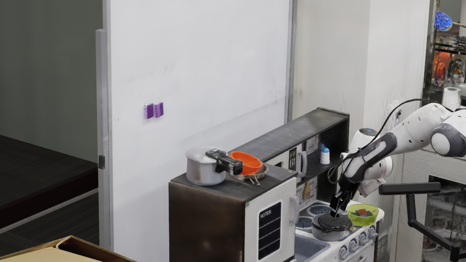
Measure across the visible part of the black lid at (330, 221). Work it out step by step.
True span ~ 12.2 cm
Edges: (317, 221), (352, 223)
Span in the image = sqrt((352 - 317)**2 + (223 - 221)**2) = 35 px
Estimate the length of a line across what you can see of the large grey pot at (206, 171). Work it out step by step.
True span ~ 7.5 cm
Edges: (211, 185), (215, 162)
Span in the image = sqrt((215 - 211)**2 + (185 - 162)**2) = 23 px
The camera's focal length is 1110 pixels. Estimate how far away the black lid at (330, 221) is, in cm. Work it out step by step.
Depth = focal length * true span / span in the image = 1110 * 12.2 / 35 = 386.9 cm
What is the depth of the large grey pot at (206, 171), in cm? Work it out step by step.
Depth = focal length * true span / span in the image = 1110 * 7.5 / 23 = 362.0 cm
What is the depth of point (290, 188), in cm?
355.4
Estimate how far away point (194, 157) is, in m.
3.45
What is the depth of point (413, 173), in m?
4.46
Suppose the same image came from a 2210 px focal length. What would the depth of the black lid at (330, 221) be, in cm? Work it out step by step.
Depth = focal length * true span / span in the image = 2210 * 12.2 / 35 = 770.3 cm
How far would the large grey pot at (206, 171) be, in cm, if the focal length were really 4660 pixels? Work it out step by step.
Depth = focal length * true span / span in the image = 4660 * 7.5 / 23 = 1519.6 cm
